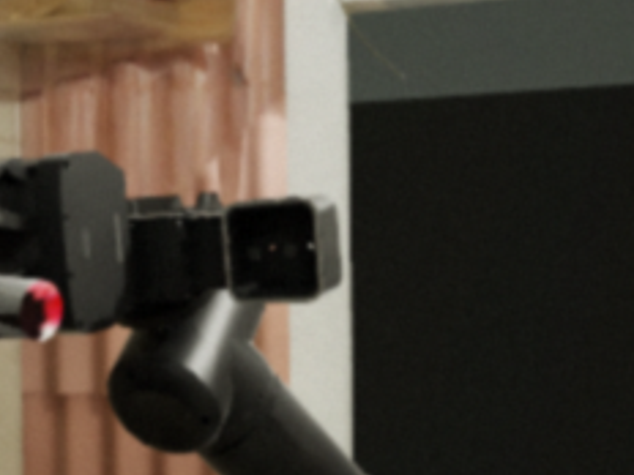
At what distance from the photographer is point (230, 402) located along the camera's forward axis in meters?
0.491

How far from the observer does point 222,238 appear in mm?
383

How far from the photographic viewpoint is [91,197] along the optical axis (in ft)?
1.147

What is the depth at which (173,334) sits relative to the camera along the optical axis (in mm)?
475

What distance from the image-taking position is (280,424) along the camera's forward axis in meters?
0.512

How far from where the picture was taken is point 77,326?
33.5cm
